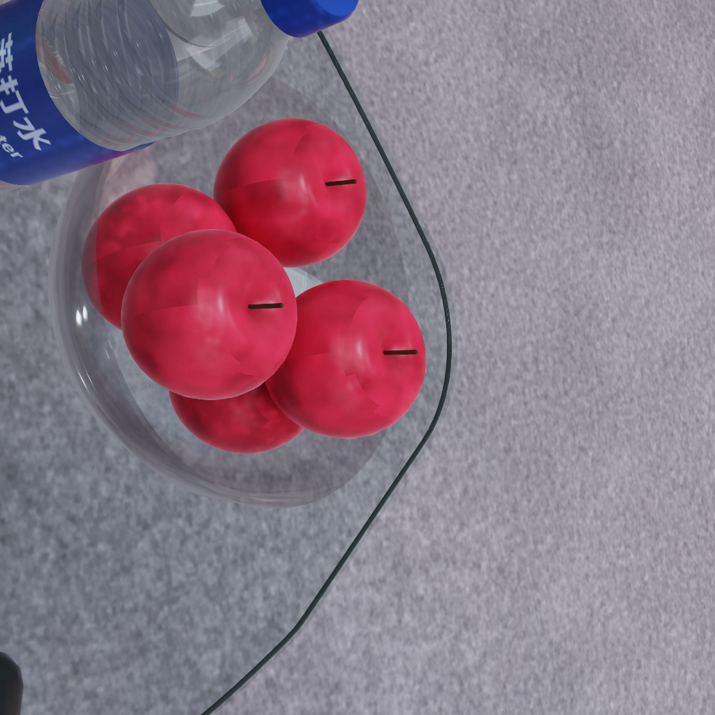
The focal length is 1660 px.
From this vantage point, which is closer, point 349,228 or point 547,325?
point 349,228

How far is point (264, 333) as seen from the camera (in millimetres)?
646

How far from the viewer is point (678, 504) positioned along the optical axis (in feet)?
5.96

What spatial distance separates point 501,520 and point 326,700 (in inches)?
11.59

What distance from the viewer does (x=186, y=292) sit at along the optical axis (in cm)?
63.2

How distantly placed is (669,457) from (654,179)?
31.6 centimetres

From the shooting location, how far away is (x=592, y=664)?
65.10 inches

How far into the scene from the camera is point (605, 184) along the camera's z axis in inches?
70.67

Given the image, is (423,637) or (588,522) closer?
(423,637)

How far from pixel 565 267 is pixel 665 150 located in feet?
0.89

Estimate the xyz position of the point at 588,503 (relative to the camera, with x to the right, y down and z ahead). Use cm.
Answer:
(23.4, 14.8, 168.7)

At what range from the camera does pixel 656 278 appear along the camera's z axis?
1.85 meters

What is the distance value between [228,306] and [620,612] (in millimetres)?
1151

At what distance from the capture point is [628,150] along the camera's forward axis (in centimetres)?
184.1

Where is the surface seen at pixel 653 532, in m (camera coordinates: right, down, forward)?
(0.315, 0.186, 1.771)

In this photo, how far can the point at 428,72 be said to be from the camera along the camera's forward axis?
1.58m

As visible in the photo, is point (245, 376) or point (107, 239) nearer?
point (245, 376)
